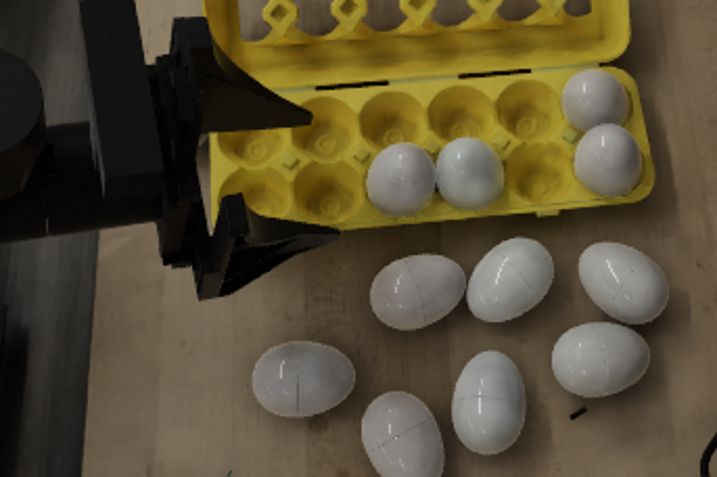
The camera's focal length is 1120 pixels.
Input: What's the grasp width for the white egg seen at column 410, row 176?
A. 8.1 cm
B. 4.6 cm
Output: B. 4.6 cm
Input: Give the depth of the white egg seen at column 410, row 176 relative to the camera.
A. 48.5 cm
B. 70.6 cm
C. 33.3 cm
Output: B. 70.6 cm
